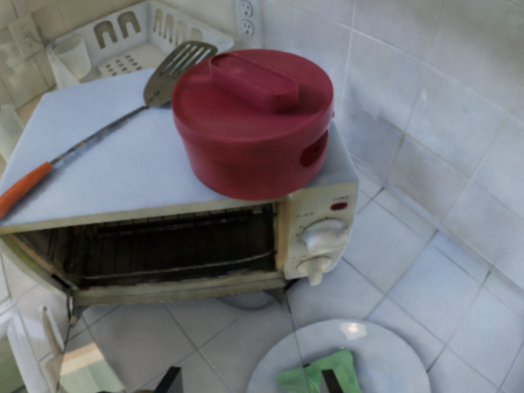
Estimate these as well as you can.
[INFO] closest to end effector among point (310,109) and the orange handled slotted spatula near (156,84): Point (310,109).
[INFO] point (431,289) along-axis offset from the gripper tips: 19.7 cm.
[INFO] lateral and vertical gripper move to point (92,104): Left by 19.0 cm and up by 22.7 cm.
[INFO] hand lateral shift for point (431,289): Right by 23.4 cm.
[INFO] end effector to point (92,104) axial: 11.3 cm.
